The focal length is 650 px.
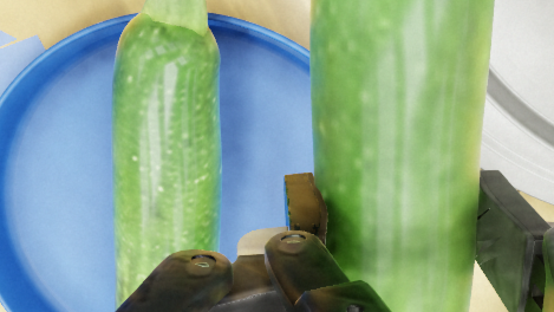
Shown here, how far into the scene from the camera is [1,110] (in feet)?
0.85

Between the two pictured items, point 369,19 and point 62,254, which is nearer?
point 369,19

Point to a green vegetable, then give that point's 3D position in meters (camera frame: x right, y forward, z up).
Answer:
(163, 122), at (-0.040, 0.225, 0.012)

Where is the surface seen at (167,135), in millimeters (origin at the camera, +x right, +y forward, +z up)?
(-39, 227, 7)

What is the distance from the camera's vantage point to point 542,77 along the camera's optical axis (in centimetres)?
27.0

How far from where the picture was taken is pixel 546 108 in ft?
0.90

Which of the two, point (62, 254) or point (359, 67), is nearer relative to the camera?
point (359, 67)

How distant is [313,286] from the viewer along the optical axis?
11.4 centimetres

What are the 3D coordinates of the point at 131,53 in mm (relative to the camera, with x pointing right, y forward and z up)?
(-50, 220, 35)

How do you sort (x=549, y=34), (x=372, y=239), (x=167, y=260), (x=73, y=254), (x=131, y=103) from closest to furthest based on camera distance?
(x=167, y=260) → (x=372, y=239) → (x=131, y=103) → (x=549, y=34) → (x=73, y=254)

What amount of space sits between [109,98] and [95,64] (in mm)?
16

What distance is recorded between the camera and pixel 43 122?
279 millimetres

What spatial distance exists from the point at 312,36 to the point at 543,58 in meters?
0.16

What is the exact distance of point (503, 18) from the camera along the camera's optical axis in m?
0.26

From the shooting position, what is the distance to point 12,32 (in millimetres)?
269

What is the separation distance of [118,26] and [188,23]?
4.1 cm

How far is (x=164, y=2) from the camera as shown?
0.715 feet

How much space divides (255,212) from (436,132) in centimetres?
16.5
